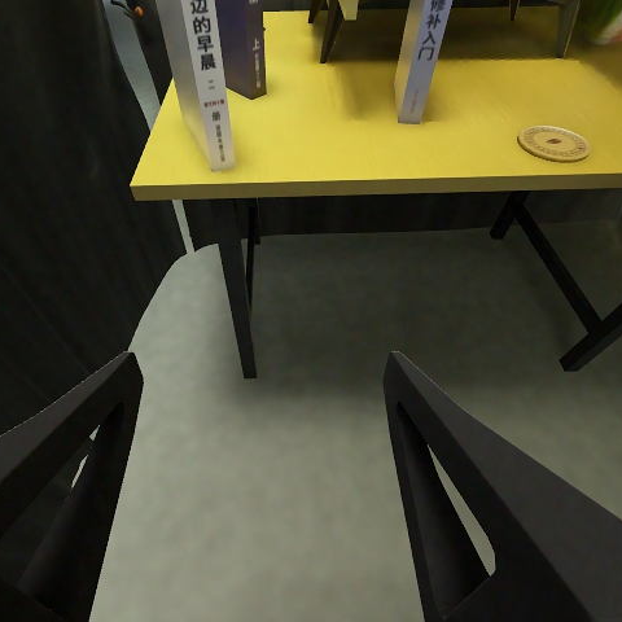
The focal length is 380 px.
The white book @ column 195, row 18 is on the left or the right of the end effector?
left
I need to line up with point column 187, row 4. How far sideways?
left by 9.2 cm
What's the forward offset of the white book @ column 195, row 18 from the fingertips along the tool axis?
42.3 cm
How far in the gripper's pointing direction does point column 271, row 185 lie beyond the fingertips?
43.5 cm
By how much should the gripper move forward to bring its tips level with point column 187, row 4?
41.8 cm
